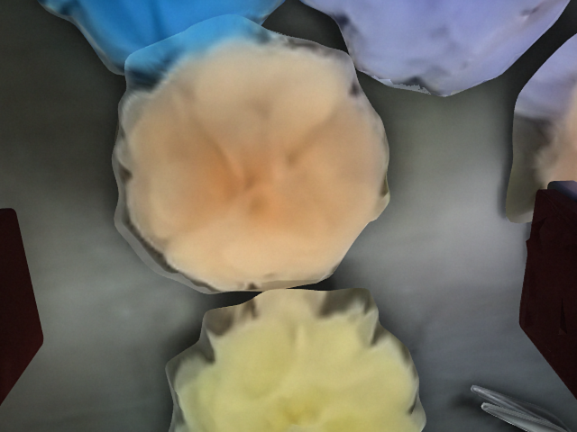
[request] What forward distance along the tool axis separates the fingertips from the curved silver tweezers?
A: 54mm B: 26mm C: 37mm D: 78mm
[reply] B
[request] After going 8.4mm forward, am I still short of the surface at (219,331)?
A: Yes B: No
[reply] A
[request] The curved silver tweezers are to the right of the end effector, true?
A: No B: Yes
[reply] B
